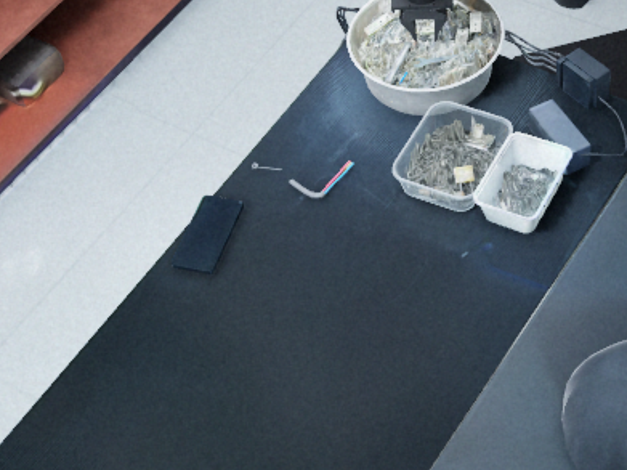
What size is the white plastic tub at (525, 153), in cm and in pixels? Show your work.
Actual size ≈ 16.7 cm
Edge pixels: (497, 223), (544, 139)
Apparent size = √((544 - 497)² + (223 - 139)²) = 96 px
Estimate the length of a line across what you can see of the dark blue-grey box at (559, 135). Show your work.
Actual size ≈ 13.8 cm
Edge pixels: (534, 105), (584, 166)
Apparent size = √((584 - 534)² + (166 - 105)²) = 79 px
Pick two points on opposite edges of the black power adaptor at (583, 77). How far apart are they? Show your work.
Actual size ≈ 11.2 cm
Edge pixels: (558, 59), (609, 97)
Apparent size = √((609 - 558)² + (97 - 59)²) = 64 px
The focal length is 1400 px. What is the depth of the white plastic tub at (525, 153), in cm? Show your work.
Depth = focal length · actual size / apparent size = 1400 · 16.7 / 96 = 243.5 cm
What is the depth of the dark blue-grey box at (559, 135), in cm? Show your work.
Depth = focal length · actual size / apparent size = 1400 · 13.8 / 79 = 244.6 cm
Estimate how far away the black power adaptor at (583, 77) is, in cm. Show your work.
Depth = focal length · actual size / apparent size = 1400 · 11.2 / 64 = 245.0 cm
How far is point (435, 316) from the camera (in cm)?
221.8
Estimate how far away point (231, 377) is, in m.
2.186
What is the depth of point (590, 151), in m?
2.400
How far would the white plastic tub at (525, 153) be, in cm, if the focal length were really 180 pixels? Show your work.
Depth = focal length · actual size / apparent size = 180 · 16.7 / 96 = 31.3 cm
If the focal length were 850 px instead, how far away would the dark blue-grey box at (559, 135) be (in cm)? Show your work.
Depth = focal length · actual size / apparent size = 850 · 13.8 / 79 = 148.5 cm
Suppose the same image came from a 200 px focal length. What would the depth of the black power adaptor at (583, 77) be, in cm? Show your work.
Depth = focal length · actual size / apparent size = 200 · 11.2 / 64 = 35.0 cm
